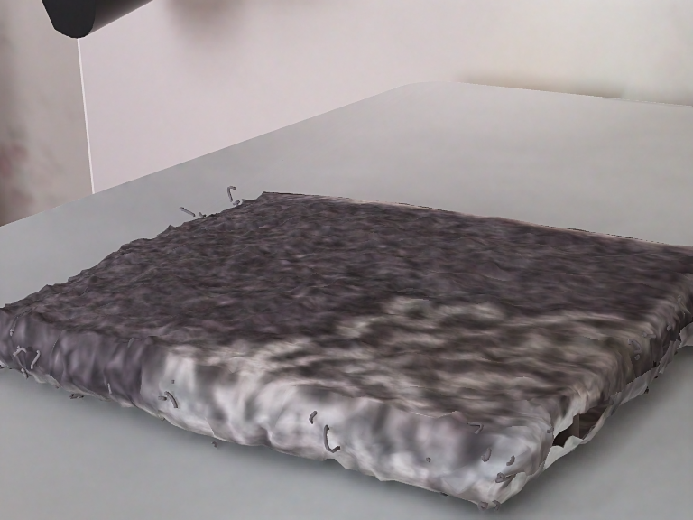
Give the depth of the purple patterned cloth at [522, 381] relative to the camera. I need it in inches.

16.4 inches

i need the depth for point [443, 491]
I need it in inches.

15.6 inches

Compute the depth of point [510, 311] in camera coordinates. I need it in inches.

18.3 inches

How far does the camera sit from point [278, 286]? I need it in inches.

19.3 inches

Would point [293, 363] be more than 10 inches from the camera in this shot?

Yes

